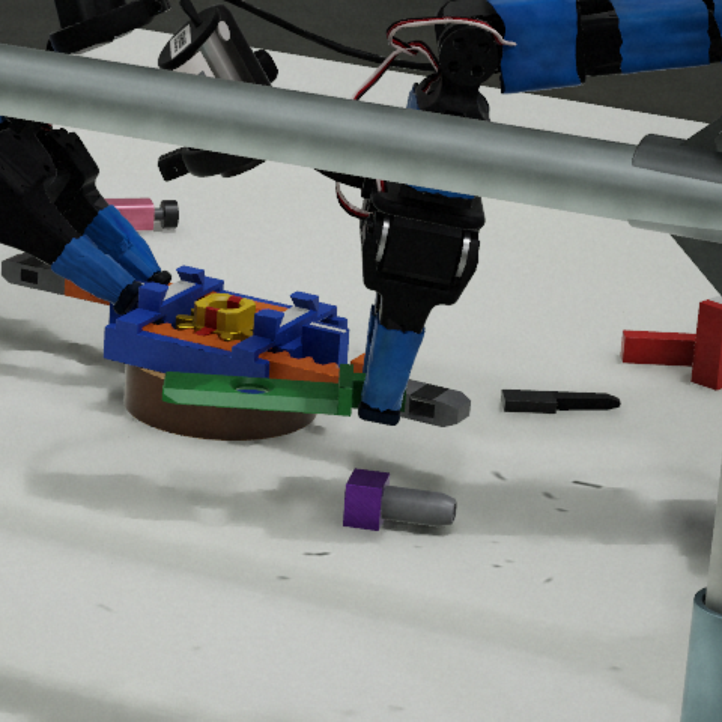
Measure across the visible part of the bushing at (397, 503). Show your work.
Real span ≈ 4.8 cm
Opposite edges: (344, 496), (455, 512)
Apparent span = √((455 - 344)² + (512 - 496)²) = 112 px
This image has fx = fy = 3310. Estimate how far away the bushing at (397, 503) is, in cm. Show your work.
Distance = focal length · real span / apparent span = 3310 · 4.8 / 112 = 141.9 cm
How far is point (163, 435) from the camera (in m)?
1.53
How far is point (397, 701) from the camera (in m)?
1.28
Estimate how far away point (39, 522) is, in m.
1.43
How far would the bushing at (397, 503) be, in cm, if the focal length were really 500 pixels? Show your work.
Distance = focal length · real span / apparent span = 500 · 4.8 / 112 = 21.4 cm
